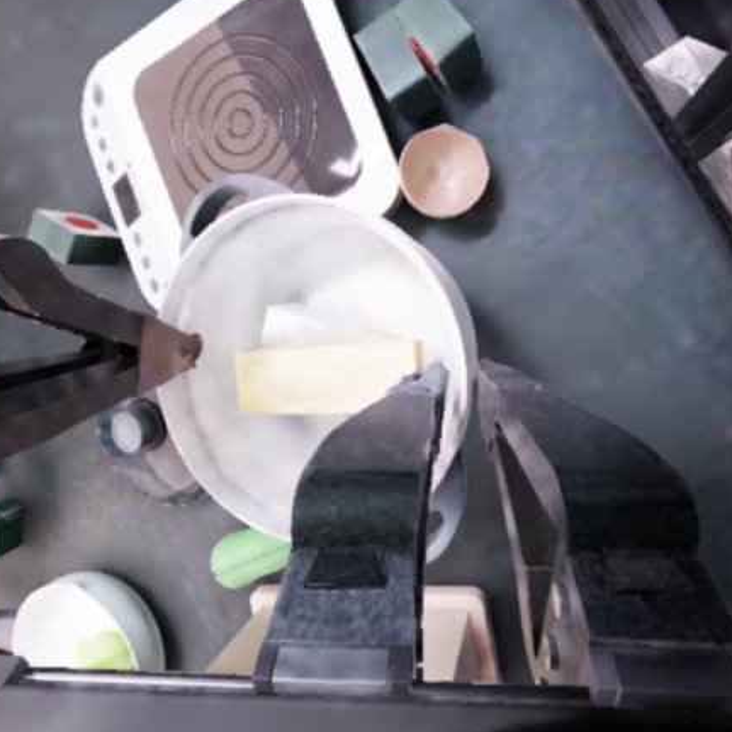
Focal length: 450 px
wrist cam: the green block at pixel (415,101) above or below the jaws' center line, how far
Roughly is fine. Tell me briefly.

Looks like 7cm up.

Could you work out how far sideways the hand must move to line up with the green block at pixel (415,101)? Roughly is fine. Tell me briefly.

My estimate is 2cm to the left.

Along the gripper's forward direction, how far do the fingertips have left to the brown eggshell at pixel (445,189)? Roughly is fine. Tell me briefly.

I'd say 12cm.

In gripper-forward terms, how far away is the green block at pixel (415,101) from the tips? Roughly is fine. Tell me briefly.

Approx. 13cm.

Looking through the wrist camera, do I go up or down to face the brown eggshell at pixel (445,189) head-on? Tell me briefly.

Go up.

